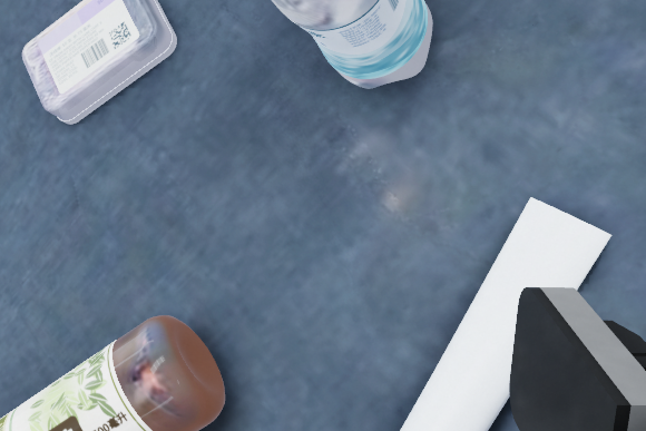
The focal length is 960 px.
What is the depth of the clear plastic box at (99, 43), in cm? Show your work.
Actual size ≈ 9.7 cm
Endpoints: (36, 91), (154, 2)
Apparent size = √((154 − 36)² + (91 − 2)²) = 148 px
Depth = focal length × actual size ÷ apparent size = 960 × 9.7 ÷ 148 = 62.9 cm
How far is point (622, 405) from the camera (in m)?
0.11
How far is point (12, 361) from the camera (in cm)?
61.3
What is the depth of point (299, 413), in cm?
52.3
